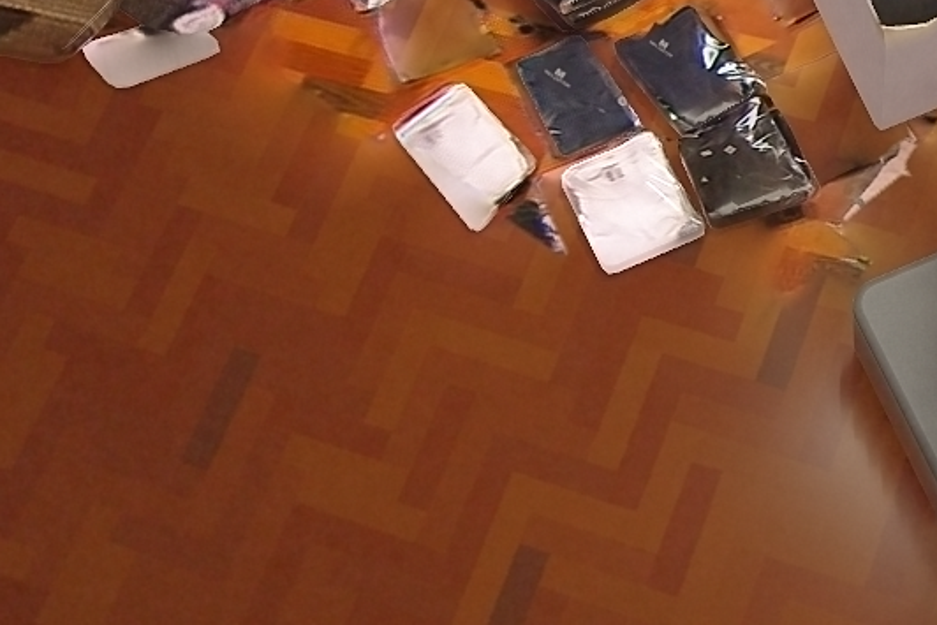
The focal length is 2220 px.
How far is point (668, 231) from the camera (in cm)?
457.3
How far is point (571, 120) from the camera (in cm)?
475.9
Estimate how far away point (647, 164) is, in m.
4.653
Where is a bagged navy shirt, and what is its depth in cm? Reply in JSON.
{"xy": [571, 94], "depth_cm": 478.7}
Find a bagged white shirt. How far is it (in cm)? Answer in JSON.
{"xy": [494, 166], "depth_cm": 472.7}
